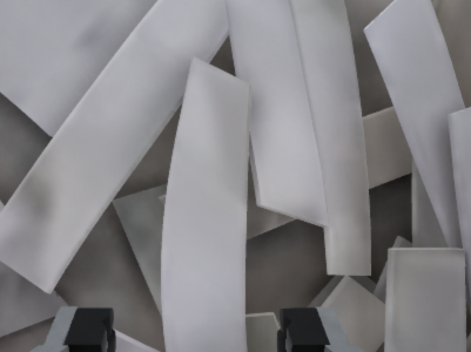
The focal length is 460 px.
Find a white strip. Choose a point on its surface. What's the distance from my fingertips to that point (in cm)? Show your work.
Where the fingertips would meet: pixel (196, 323), depth ≈ 13.6 cm
White strip: pixel (220, 255), depth ≈ 16.0 cm
Forward = object depth − fingertip depth = 16.0 − 13.6 = 2.4 cm
Right of the fingertips ≈ 0.8 cm
Down from the fingertips ≈ -1.6 cm
Distance = √(forward² + right² + down²) = √(2.4² + 0.8² + (-1.6)²) = 3.0 cm
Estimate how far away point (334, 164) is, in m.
0.172
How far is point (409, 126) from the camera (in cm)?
16.8
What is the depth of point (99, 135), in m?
0.175
